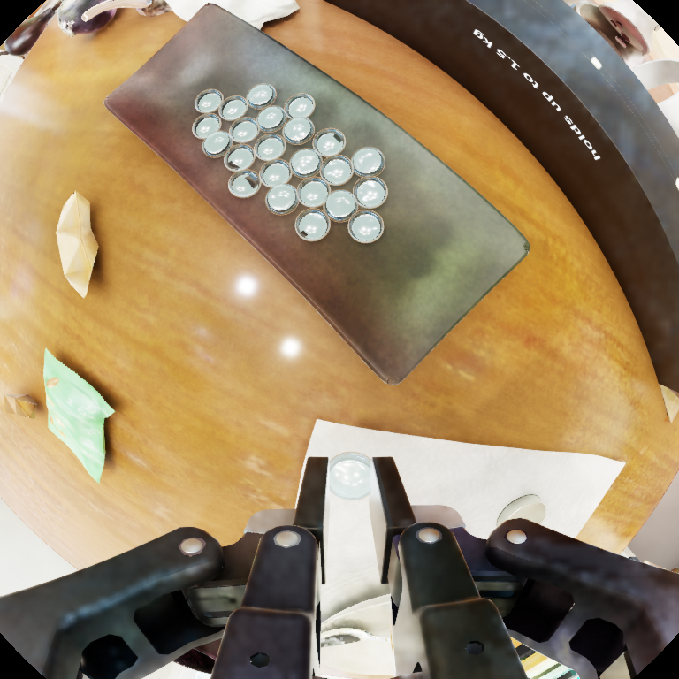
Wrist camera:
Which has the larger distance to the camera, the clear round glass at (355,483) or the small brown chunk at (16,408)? The small brown chunk
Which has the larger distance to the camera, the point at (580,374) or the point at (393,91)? The point at (580,374)
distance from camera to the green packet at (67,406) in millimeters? ~166mm
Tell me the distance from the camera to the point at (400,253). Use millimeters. ~148mm
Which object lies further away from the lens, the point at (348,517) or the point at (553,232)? The point at (348,517)
